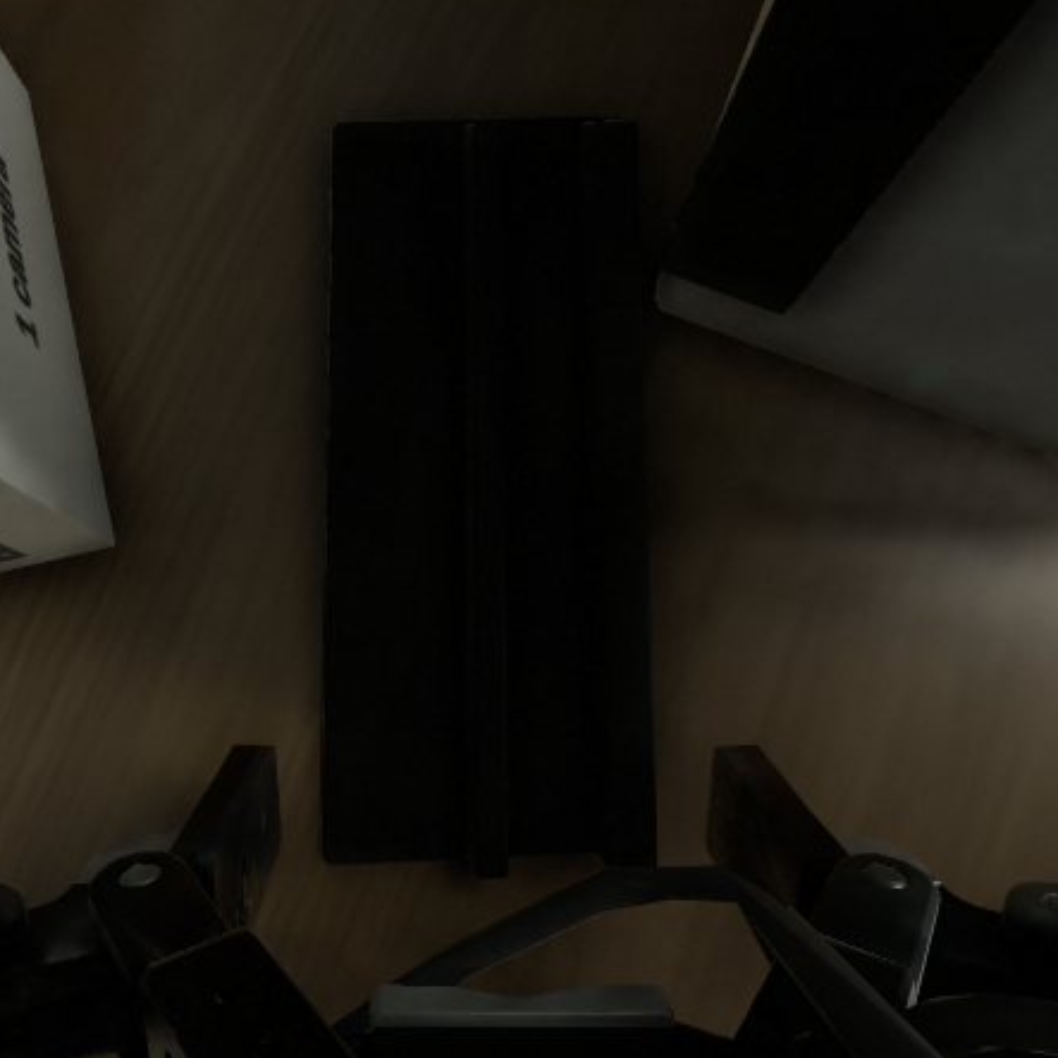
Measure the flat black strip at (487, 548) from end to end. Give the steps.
Actual span ≈ 15.7 cm
Edge pixels: (487, 120), (487, 878)
Span in pixels = 878 − 120 = 758 px
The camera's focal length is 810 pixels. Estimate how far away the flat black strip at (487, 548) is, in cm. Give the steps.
Distance from the camera = focal length × actual span ÷ span in pixels = 810 × 15.7 ÷ 758 = 16.8 cm
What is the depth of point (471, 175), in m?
0.174
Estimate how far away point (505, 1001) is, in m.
0.082
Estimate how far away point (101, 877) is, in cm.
10.1
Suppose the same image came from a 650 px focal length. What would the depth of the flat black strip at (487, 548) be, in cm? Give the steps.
Distance from the camera = focal length × actual span ÷ span in pixels = 650 × 15.7 ÷ 758 = 13.5 cm
